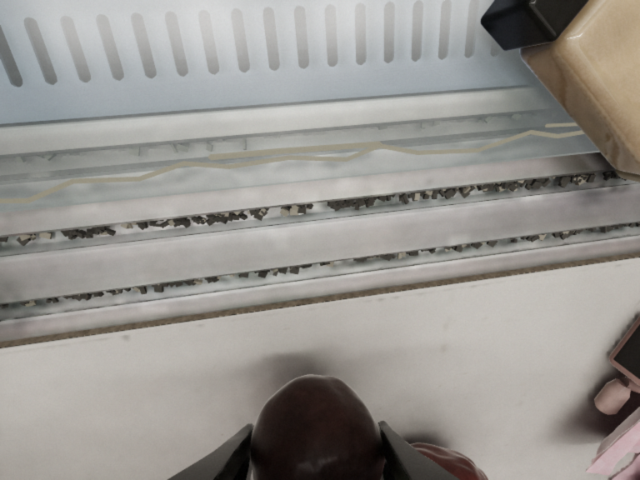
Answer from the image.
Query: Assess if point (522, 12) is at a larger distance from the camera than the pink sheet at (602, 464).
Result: no
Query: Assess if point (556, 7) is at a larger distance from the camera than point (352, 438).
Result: no
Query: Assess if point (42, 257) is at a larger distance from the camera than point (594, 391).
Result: no
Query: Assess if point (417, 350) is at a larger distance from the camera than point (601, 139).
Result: yes
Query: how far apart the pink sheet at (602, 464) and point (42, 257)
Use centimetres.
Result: around 32.2 cm
